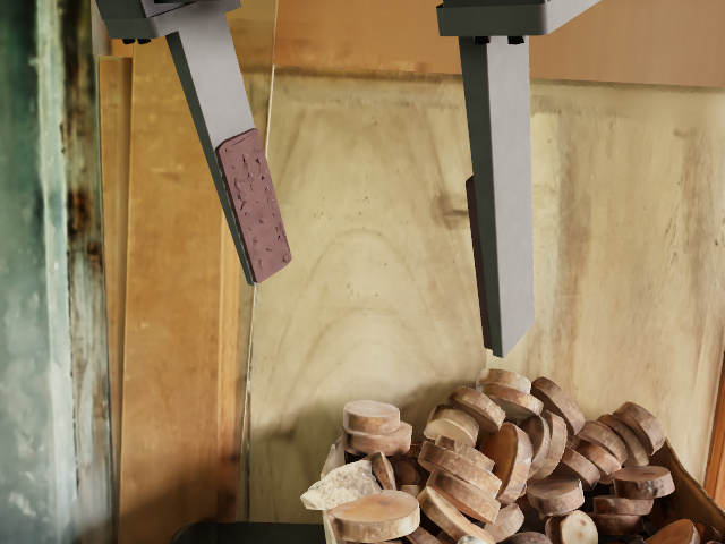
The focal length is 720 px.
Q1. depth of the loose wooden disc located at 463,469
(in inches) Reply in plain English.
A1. The distance from the camera to the loose wooden disc located at 463,469 comes out to 27.0in.

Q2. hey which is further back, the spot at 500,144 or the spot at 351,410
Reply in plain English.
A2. Between the spot at 500,144 and the spot at 351,410, the greater distance from the camera belongs to the spot at 351,410.

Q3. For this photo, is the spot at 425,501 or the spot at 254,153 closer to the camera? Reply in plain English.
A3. Comparing the spot at 425,501 and the spot at 254,153, the smaller distance from the camera belongs to the spot at 254,153.

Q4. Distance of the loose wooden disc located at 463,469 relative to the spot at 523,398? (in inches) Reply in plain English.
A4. The distance of the spot at 523,398 from the loose wooden disc located at 463,469 is about 4.7in.

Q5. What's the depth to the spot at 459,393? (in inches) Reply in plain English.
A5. From the look of it, the spot at 459,393 is 30.5in from the camera.

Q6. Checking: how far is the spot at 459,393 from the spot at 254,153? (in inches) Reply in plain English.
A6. Measured point to point, the spot at 459,393 and the spot at 254,153 are 22.2in apart.

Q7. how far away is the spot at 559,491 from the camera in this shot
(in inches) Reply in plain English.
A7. The range from the camera to the spot at 559,491 is 29.0in.

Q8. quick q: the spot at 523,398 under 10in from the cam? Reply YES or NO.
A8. NO.

